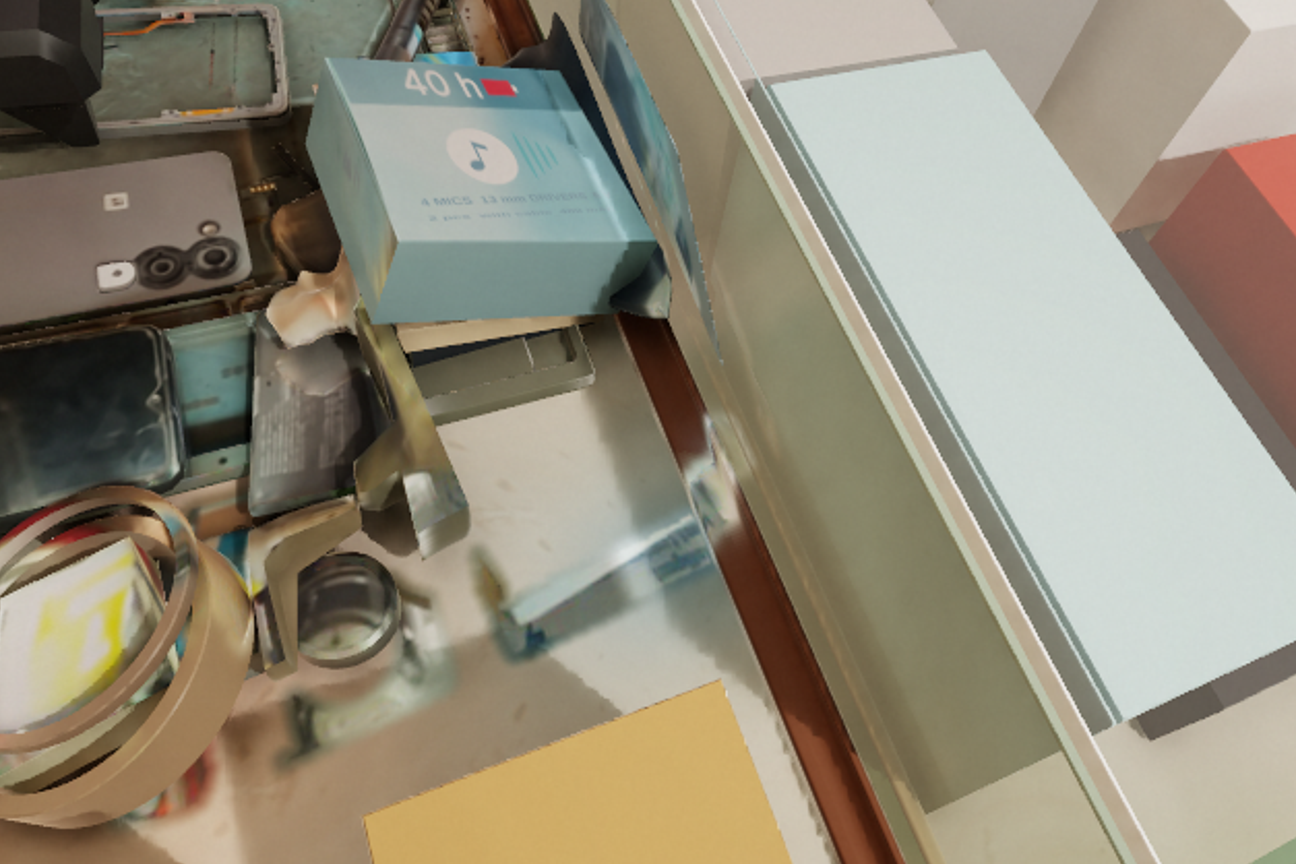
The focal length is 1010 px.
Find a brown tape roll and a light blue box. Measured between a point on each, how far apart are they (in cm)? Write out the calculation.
Brown tape roll: at (201, 670), depth ≈ 29.7 cm
Light blue box: at (515, 230), depth ≈ 35.6 cm
Difference in the image plane ≈ 15.9 cm
Depth difference = 35.6 - 29.7 = 5.9 cm
Total distance = √(difference in the image plane² + depth difference²) = √(15.9² + 5.9²) = 17.0 cm
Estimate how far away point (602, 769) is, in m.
0.246
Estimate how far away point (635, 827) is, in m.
0.241
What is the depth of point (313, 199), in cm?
42.5
